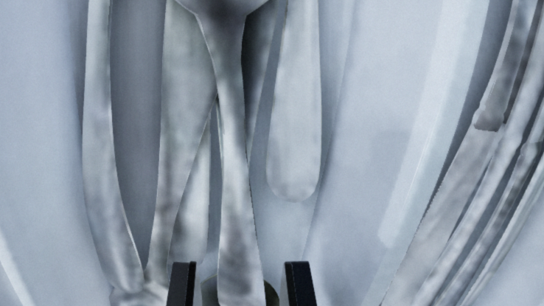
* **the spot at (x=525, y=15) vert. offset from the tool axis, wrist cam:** 8 cm up.
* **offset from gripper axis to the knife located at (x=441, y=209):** 7 cm right, 1 cm up.
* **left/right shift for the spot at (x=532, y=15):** 8 cm right.
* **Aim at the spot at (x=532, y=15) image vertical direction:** Up.
